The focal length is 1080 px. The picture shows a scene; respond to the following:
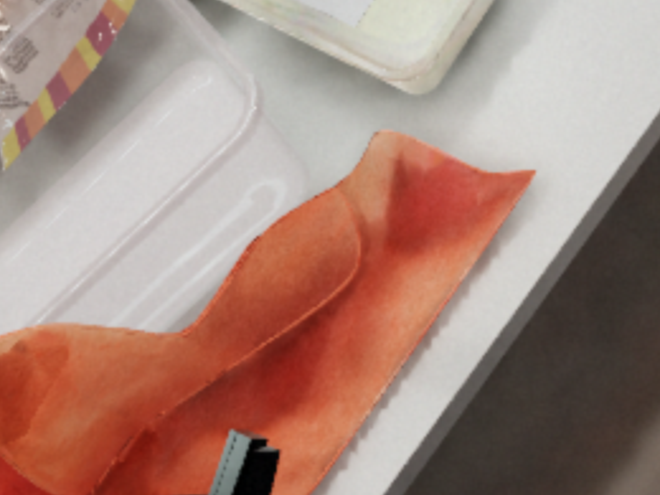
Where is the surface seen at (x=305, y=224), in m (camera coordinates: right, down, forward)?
(-0.012, -0.011, 0.529)

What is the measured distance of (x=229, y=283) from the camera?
0.51 metres

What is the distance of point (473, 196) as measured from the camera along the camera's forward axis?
500 mm

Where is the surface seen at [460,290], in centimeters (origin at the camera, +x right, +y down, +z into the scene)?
(6.2, 2.1, 50.8)

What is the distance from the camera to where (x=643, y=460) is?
1.17m

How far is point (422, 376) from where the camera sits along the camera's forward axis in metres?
0.50

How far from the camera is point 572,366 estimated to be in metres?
1.23

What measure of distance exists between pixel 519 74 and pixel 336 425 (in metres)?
0.19

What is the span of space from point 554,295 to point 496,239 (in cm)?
77.7

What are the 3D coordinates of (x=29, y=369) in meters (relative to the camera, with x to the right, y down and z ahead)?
(-0.125, 0.051, 0.449)

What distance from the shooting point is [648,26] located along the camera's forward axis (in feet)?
1.70

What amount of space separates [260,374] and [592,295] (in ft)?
2.63

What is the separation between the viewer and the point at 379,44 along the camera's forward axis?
531 mm

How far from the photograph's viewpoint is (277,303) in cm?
51.2

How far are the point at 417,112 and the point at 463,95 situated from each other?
25 millimetres

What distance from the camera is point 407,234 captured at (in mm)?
515
